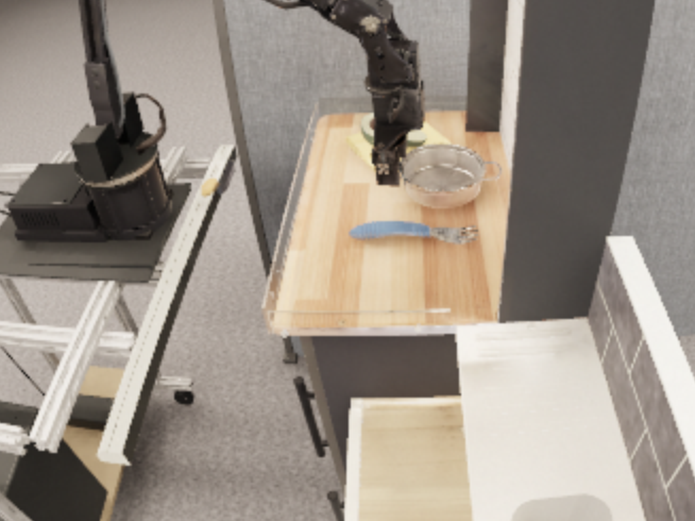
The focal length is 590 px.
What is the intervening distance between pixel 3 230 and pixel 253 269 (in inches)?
33.55

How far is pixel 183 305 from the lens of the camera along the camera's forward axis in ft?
4.66

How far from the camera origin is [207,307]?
4.628 ft

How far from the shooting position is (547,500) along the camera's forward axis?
1.279 feet

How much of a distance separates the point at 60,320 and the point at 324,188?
3.403ft

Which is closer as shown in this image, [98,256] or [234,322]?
[98,256]

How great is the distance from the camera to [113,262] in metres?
0.61

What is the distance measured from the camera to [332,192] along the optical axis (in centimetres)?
68.7

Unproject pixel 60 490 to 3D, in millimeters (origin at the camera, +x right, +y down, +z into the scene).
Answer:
(-453, 364, 811)

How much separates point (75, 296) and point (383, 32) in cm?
128.2

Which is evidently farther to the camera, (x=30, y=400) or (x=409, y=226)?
(x=30, y=400)

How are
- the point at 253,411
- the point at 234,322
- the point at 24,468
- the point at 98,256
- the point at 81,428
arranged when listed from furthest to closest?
the point at 234,322, the point at 253,411, the point at 81,428, the point at 24,468, the point at 98,256

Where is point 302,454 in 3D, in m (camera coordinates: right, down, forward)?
(-0.093, 0.371, 1.099)

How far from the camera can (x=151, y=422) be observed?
3.849 ft

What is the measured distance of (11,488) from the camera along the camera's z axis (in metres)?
0.69

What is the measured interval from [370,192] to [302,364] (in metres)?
0.67

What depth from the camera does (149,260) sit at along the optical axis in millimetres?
606
